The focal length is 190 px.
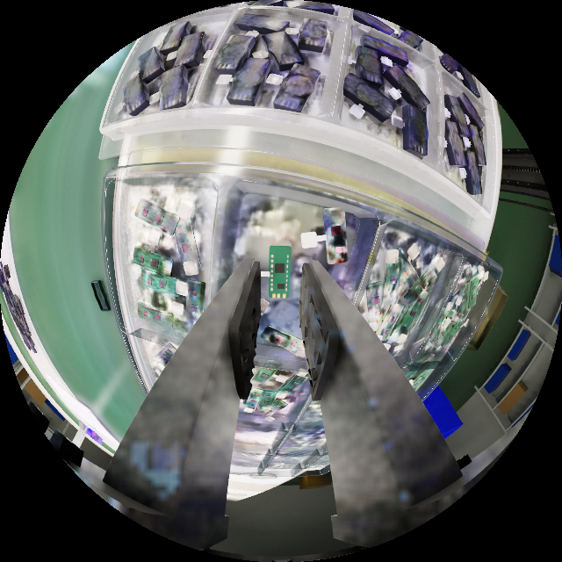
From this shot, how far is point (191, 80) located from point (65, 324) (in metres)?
0.347

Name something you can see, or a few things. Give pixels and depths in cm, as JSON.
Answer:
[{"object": "small green circuit board", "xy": [277, 287], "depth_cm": 10.3}]

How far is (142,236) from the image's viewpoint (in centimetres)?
9.1

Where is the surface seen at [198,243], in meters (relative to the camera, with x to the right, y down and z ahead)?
(-0.043, -0.020, 0.094)

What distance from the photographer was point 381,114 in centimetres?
6.7

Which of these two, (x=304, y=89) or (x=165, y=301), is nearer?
(x=304, y=89)

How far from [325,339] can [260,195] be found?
74 mm

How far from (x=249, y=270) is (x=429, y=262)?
4.44 inches

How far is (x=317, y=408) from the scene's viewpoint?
0.155 metres

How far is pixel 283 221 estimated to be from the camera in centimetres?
9.1

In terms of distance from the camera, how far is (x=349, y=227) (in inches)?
3.62

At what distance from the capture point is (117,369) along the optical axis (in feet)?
0.600

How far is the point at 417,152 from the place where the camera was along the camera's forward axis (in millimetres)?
75

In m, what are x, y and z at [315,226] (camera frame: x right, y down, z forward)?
(0.017, -0.027, 0.092)

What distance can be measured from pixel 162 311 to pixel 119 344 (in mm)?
135

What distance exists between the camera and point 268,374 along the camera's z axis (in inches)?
5.10

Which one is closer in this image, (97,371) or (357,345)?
(357,345)

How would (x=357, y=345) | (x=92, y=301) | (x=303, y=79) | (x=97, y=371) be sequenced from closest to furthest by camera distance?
(x=357, y=345), (x=303, y=79), (x=92, y=301), (x=97, y=371)
